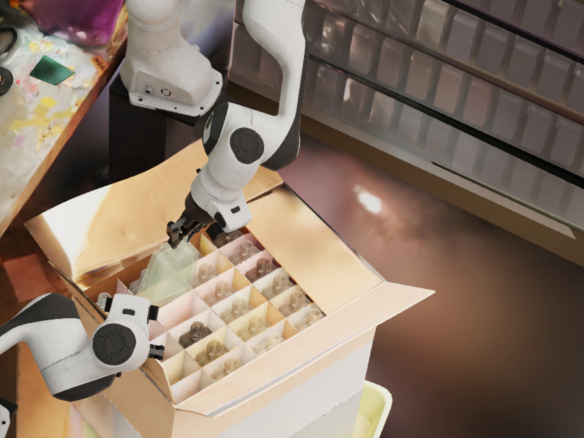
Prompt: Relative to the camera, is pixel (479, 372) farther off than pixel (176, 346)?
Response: yes

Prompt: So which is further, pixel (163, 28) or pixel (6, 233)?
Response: pixel (6, 233)

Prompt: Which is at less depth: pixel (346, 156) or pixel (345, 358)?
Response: pixel (345, 358)

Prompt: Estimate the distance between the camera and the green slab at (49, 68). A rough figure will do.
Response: 424 centimeters

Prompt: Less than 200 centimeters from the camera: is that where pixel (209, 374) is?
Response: no

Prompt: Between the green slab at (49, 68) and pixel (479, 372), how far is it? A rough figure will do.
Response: 128 centimeters

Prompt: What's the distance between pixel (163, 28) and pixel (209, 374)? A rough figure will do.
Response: 74 centimeters

